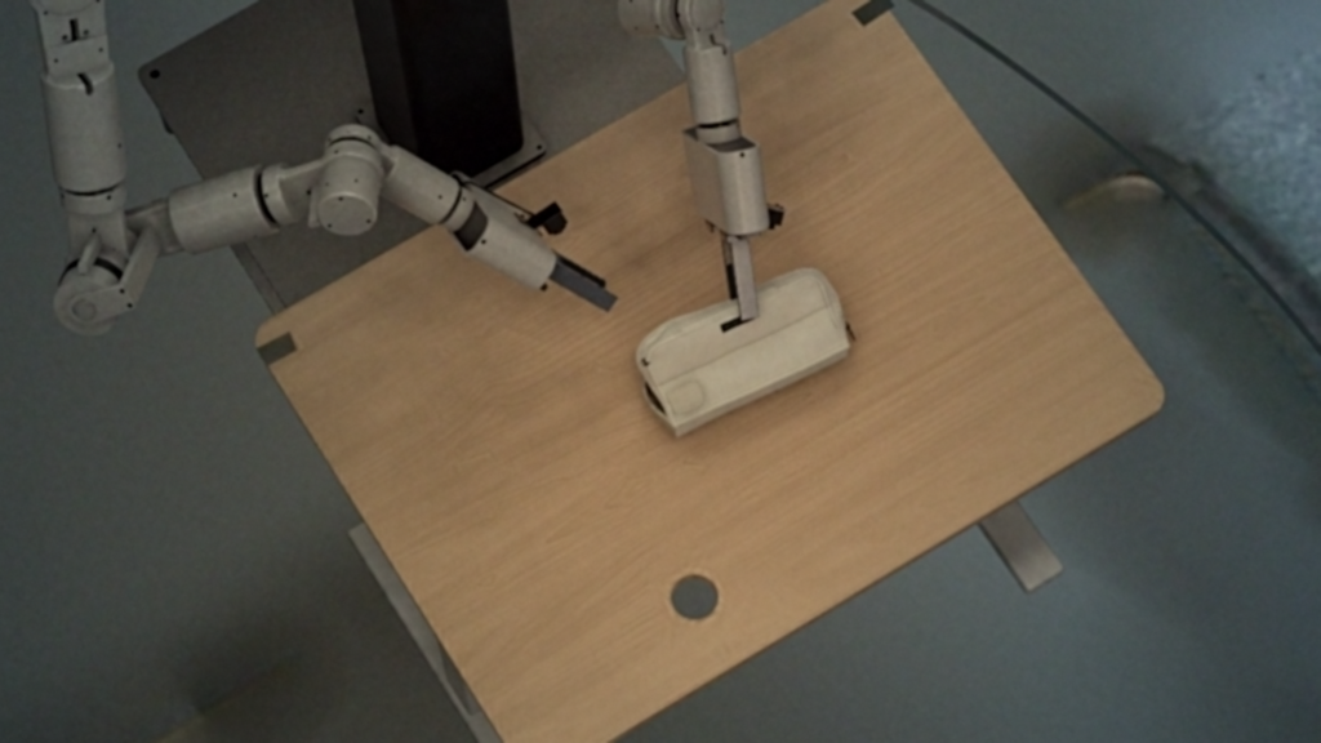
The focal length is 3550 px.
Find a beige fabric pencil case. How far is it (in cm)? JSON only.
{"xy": [725, 351], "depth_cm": 373.3}
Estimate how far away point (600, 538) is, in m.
3.742
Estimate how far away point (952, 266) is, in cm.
384.9
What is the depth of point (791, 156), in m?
3.898
